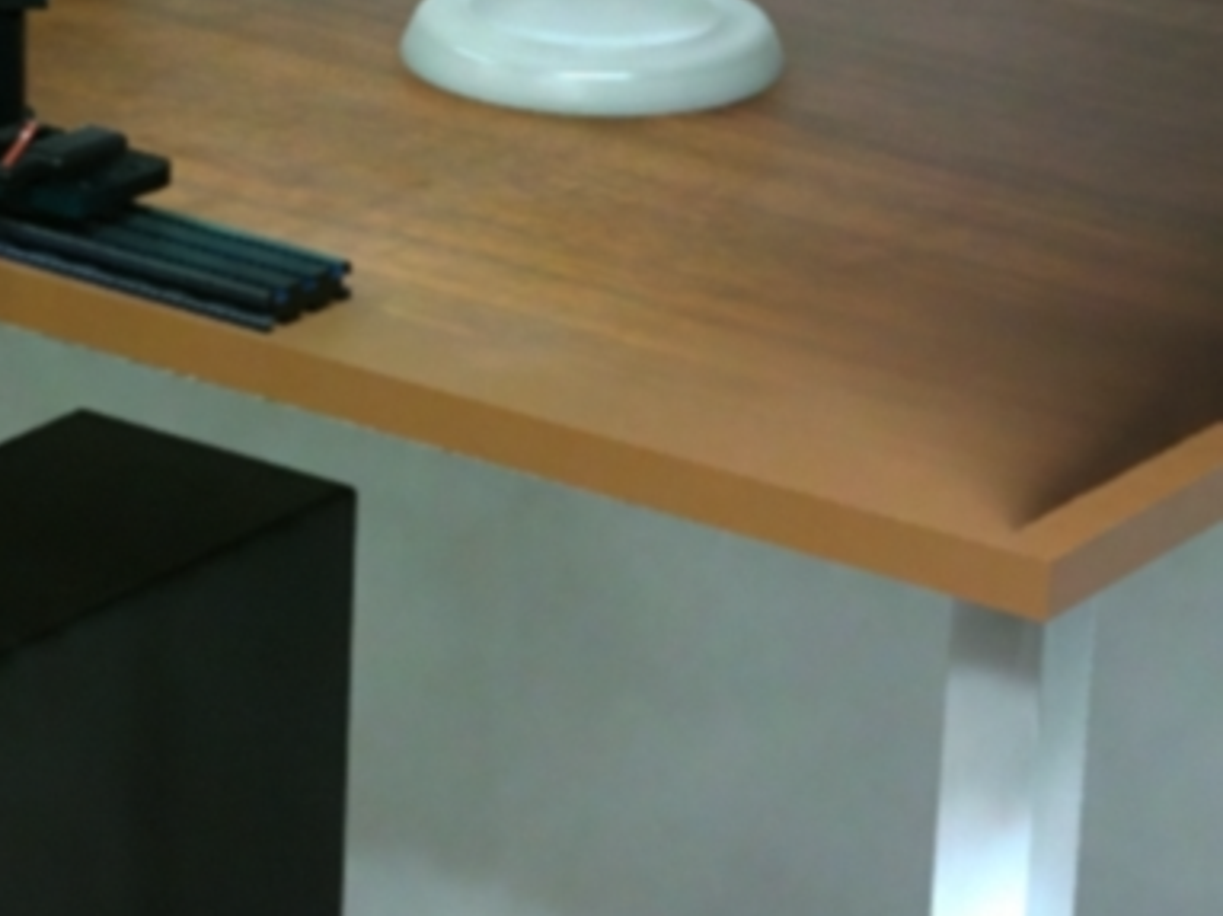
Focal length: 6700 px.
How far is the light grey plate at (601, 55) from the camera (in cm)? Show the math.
Real size ≈ 17.9 cm
Edge pixels: (403, 39), (779, 39)
Size in the image = 779 − 403 = 376 px
Distance = focal length × real size / size in the image = 6700 × 17.9 / 376 = 319.0 cm
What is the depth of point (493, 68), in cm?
315.6
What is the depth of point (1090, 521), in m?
2.66
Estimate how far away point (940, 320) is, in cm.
287.9
